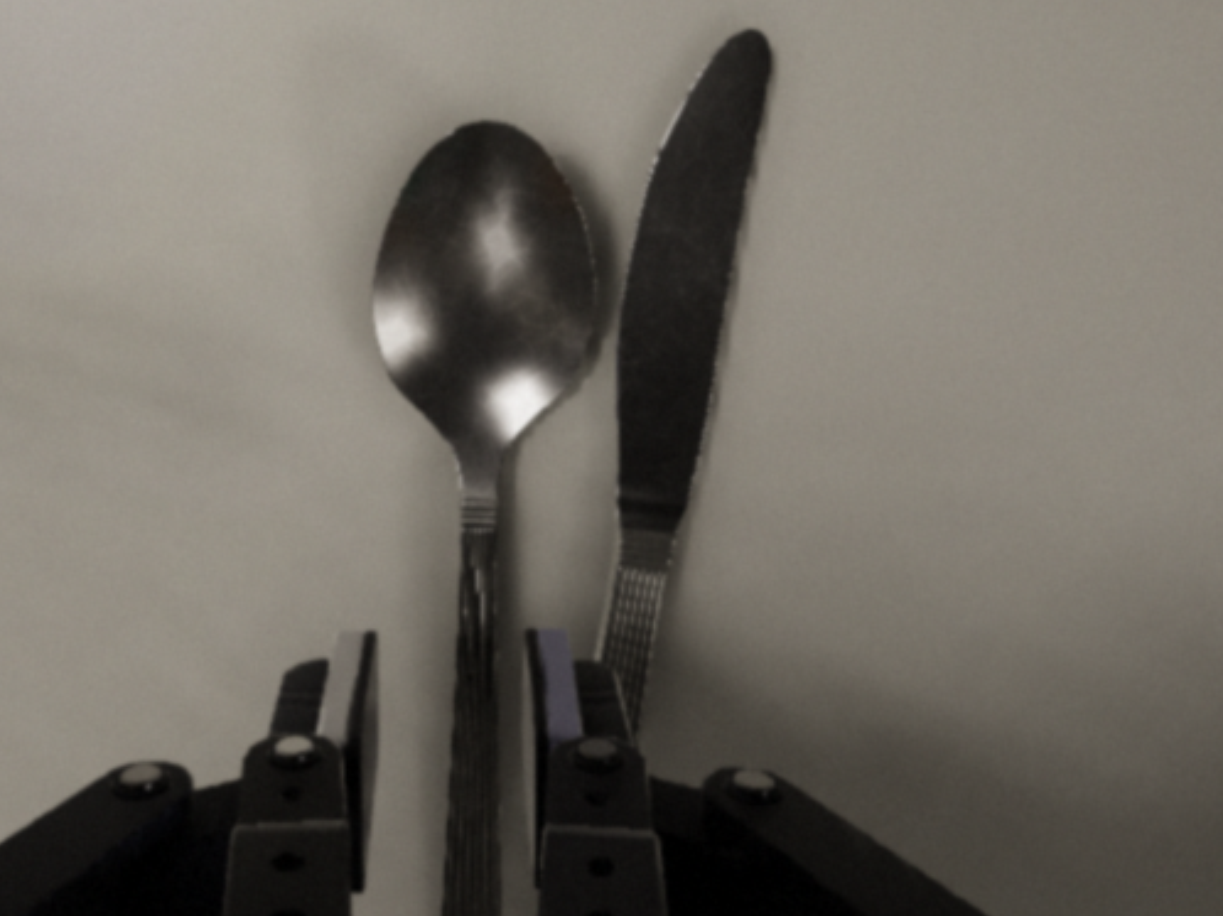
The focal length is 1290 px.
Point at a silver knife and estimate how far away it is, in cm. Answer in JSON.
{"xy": [701, 168], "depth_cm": 23.5}
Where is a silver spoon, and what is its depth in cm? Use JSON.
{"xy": [524, 320], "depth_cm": 24.1}
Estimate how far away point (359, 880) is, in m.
0.17
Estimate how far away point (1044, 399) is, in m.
0.25
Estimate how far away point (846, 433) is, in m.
0.25
